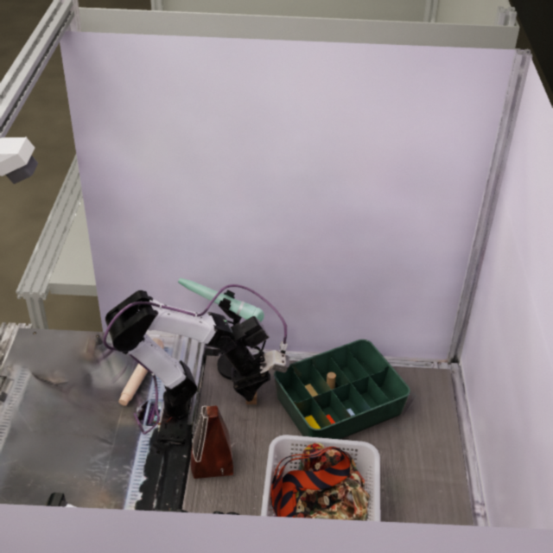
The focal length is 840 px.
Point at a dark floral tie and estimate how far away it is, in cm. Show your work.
Position in the image: (310, 501)
Edges: (298, 502), (329, 507)
Size in the image = sqrt((329 - 298)^2 + (507 - 502)^2) = 31 px
Real size ≈ 7.6 cm
Depth = focal length * real size / size in the image = 840 * 7.6 / 31 = 205.9 cm
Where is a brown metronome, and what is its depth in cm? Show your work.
Position in the image: (212, 462)
Edges: (192, 443), (230, 439)
Size in the image = sqrt((230 - 192)^2 + (443 - 439)^2) = 38 px
Real size ≈ 9.2 cm
Depth = focal length * real size / size in the image = 840 * 9.2 / 38 = 203.4 cm
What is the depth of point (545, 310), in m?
1.654
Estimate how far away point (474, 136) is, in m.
2.019
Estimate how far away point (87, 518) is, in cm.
94.9
